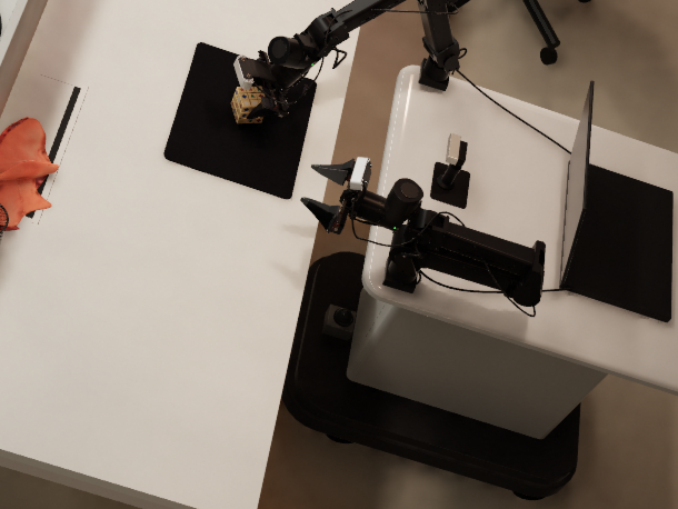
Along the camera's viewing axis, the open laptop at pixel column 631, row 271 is 11.4 ft out.
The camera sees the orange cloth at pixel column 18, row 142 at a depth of 10.3 ft.
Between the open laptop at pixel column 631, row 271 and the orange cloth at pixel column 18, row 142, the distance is 4.5 ft.
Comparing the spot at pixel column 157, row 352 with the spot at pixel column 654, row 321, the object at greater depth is the spot at pixel column 654, row 321.
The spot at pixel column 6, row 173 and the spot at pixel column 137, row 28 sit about 1.9 ft from each other.
